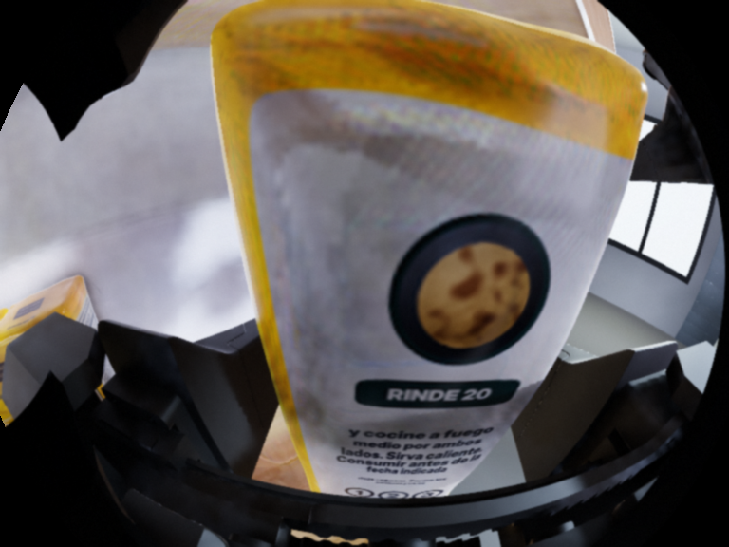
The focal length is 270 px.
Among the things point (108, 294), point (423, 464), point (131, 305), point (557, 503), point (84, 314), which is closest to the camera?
point (557, 503)

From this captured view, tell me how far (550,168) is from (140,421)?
0.087 m

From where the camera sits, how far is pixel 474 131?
27 millimetres

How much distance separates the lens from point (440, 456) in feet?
0.202

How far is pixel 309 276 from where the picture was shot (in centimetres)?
3.8

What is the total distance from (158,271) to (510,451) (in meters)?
1.756

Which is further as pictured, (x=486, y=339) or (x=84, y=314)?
(x=84, y=314)

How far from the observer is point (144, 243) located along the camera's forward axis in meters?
0.207

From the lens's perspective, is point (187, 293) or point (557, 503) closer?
point (557, 503)

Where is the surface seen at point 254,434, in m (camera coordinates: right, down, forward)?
(-0.033, 0.049, 0.067)

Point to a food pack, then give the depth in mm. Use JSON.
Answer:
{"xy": [408, 258], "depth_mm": 36}

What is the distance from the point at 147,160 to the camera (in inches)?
7.10

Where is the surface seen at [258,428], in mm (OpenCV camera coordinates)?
(-33, 48, 69)

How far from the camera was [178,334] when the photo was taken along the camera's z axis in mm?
265

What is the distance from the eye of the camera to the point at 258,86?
2.6 cm

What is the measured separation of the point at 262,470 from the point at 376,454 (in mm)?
238

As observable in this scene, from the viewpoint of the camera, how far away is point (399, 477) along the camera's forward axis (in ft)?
0.230
